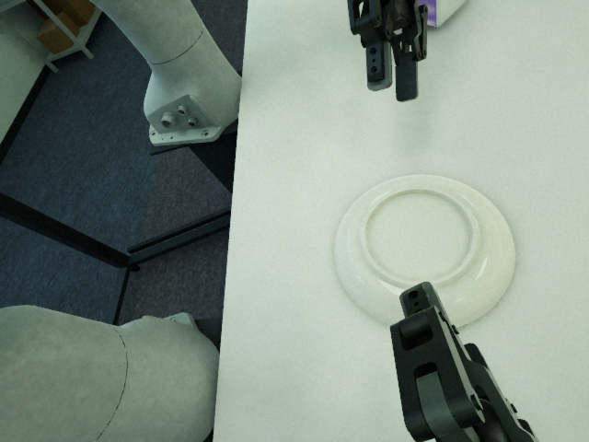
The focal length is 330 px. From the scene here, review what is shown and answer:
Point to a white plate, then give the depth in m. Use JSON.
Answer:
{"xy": [448, 254], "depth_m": 0.322}

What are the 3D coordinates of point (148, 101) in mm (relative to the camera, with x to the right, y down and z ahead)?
(-262, -214, 592)

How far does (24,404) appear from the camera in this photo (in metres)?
0.204

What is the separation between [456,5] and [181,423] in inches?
26.17

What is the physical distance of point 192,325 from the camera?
1.415ft

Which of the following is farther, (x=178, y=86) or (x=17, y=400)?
(x=178, y=86)

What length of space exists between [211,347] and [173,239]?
42.27 inches

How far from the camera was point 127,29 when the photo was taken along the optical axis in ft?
1.521

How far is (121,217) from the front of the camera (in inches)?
67.88

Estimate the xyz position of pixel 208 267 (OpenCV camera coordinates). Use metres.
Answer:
(-0.364, 0.197, 1.397)

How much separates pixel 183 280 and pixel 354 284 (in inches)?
47.34

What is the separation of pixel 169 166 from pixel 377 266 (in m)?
1.680

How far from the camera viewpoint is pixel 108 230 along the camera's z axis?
5.620 ft

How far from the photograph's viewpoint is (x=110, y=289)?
151.9 centimetres

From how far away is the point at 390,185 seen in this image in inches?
14.99

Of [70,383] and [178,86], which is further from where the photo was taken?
[178,86]

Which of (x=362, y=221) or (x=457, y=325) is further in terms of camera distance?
(x=362, y=221)

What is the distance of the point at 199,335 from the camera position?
1.370ft
